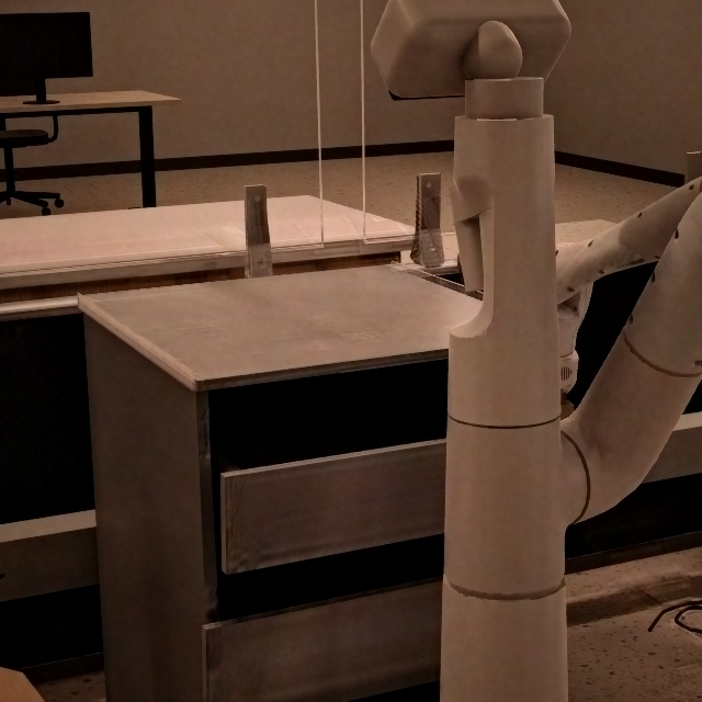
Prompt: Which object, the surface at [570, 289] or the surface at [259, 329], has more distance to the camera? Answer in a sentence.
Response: It would be the surface at [259, 329].

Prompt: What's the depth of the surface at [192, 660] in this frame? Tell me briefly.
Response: 2.24 meters, roughly.

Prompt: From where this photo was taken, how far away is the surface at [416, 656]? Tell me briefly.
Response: 2.31 meters.

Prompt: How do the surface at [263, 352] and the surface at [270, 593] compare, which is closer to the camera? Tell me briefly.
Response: Looks like the surface at [263, 352].

